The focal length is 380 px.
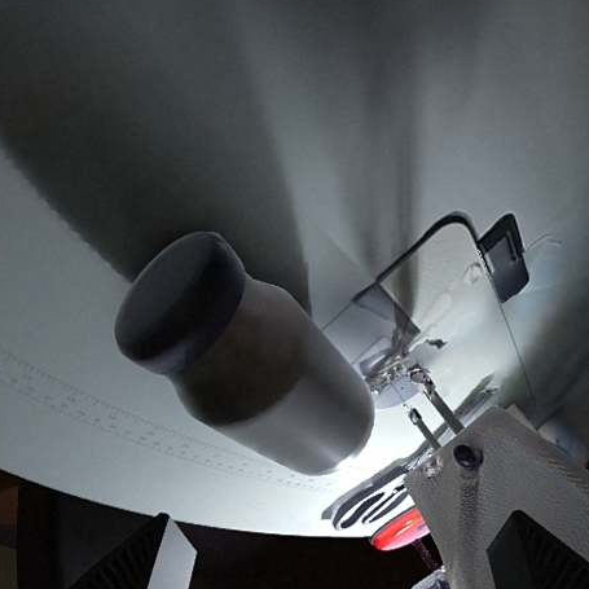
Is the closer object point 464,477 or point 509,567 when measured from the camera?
point 509,567

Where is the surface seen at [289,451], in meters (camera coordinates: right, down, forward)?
(-0.003, 0.058, 0.131)

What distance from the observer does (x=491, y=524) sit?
0.122 metres

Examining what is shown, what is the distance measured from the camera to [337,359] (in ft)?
0.472

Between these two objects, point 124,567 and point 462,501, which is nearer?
point 124,567

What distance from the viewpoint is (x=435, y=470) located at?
15.2cm

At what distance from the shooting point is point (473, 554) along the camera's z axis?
0.391ft

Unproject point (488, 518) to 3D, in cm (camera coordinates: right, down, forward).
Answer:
(8.0, 9.6, 12.4)

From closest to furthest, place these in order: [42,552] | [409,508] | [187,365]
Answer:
[187,365], [42,552], [409,508]

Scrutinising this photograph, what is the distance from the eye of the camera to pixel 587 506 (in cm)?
9.9

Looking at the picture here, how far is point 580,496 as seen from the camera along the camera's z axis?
103 millimetres

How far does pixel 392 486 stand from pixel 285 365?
0.936 ft

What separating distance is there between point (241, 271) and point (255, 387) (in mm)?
35

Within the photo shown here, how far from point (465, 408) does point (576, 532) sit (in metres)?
0.210

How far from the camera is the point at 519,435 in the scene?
5.29 inches

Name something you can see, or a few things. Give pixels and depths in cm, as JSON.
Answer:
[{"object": "container", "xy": [321, 407], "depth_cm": 12.7}]

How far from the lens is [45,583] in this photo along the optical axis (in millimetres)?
236

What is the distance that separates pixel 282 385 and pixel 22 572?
486mm
